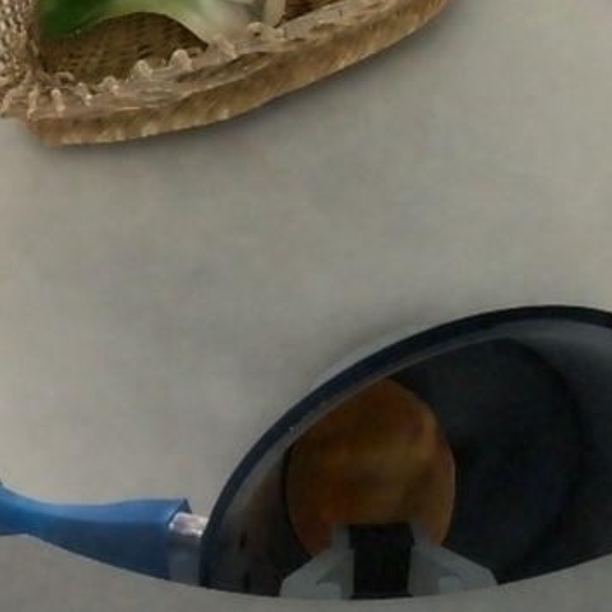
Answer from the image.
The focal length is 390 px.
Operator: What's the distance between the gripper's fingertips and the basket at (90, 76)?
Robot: around 25.4 cm
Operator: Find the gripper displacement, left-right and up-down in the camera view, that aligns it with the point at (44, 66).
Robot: left: 19.7 cm, up: 21.6 cm
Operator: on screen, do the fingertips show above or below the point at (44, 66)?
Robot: below
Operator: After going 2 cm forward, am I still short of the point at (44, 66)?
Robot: yes
